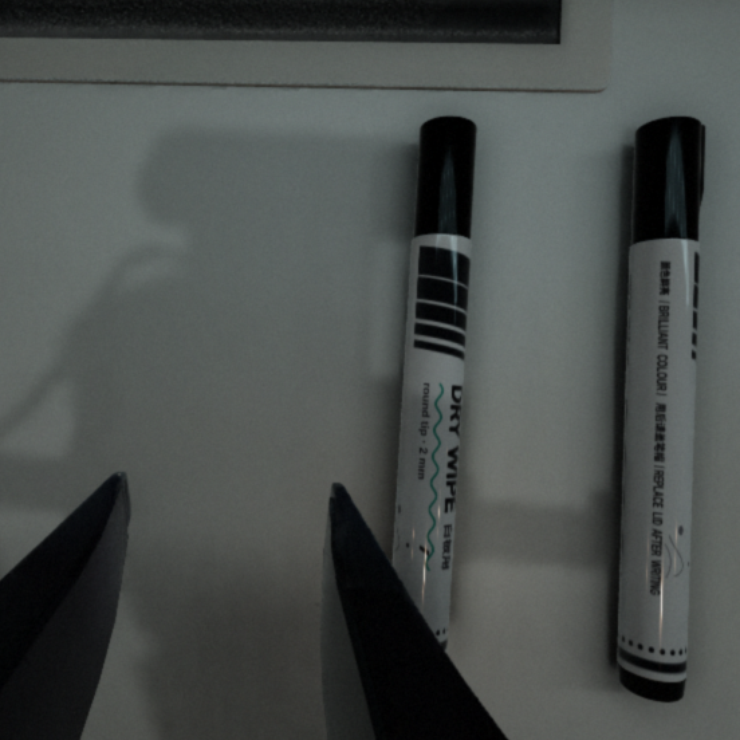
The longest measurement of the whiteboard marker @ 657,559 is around four inches.
